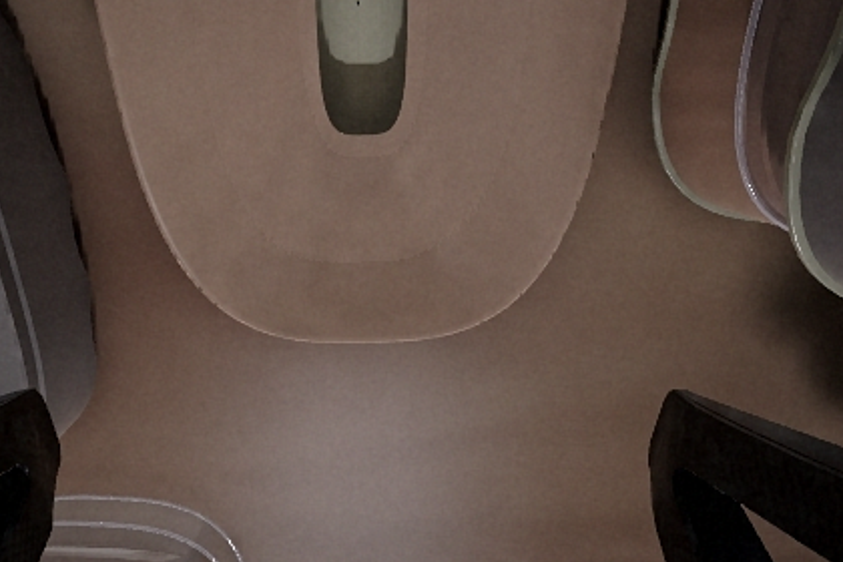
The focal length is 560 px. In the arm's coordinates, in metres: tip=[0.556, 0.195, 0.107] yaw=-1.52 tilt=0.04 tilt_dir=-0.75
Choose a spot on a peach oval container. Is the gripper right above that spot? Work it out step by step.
Peach oval container: at (304, 257)
Where the gripper would land: (348, 307)
Error right in the picture ≈ -0.010 m
Error up in the picture ≈ 0.009 m
Picture right, in the arm's axes = (cos(yaw), sin(yaw)) = (cos(-1.52), sin(-1.52)) = (0.051, -0.999)
Picture up, in the arm's axes = (-sin(yaw), cos(yaw)) = (0.999, 0.051)
Move = error right * picture right + error up * picture up = -0.010 * (0.051, -0.999) + 0.009 * (0.999, 0.051) = (0.008, 0.010) m
Target = tip + move = (0.556, 0.195) + (0.008, 0.010) = (0.564, 0.205) m
Length of the move = sqrt(0.008^2 + 0.010^2) = 0.013 m
Lined up (within 0.02 m)? 0.013 < 0.02, so yes
